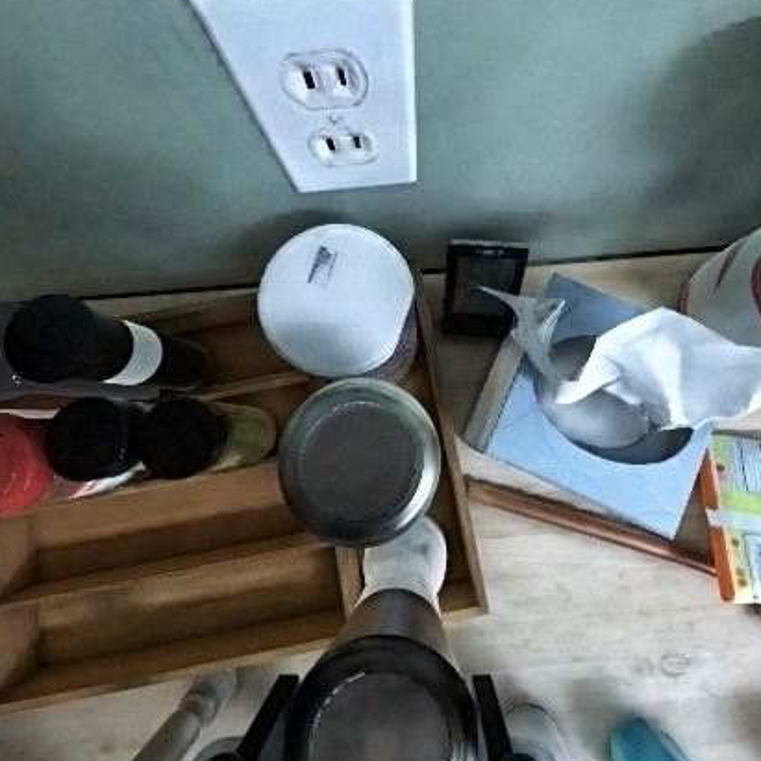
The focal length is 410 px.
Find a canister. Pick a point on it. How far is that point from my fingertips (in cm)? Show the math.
Where the fingertips would meet: at (387, 693), depth ≈ 15.1 cm
Canister: at (361, 324), depth ≈ 21.8 cm
Ahead = object depth - fingertip depth = 21.8 - 15.1 = 6.7 cm
Right of the fingertips ≈ -2.0 cm
Down from the fingertips ≈ -14.2 cm
Distance = √(ahead² + right² + down²) = √(6.7² + (-2.0)² + (-14.2)²) = 15.8 cm
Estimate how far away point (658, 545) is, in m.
0.33
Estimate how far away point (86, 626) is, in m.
0.33
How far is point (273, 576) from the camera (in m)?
0.33
